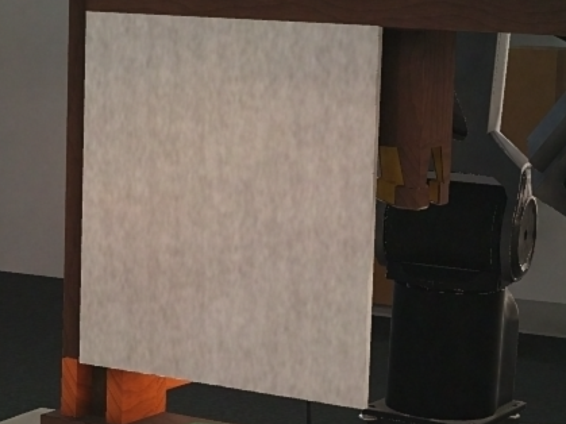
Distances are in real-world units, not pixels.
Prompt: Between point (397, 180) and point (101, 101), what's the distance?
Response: about 4.9 inches

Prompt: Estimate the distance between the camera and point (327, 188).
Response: about 28.8 inches

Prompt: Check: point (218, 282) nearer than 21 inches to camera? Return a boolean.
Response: false

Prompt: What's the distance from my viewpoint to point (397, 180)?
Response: about 28.9 inches

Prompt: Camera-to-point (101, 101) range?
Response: about 30.6 inches

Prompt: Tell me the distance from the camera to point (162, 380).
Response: about 32.4 inches

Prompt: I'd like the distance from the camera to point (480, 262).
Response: about 50.1 inches

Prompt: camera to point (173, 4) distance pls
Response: about 29.8 inches

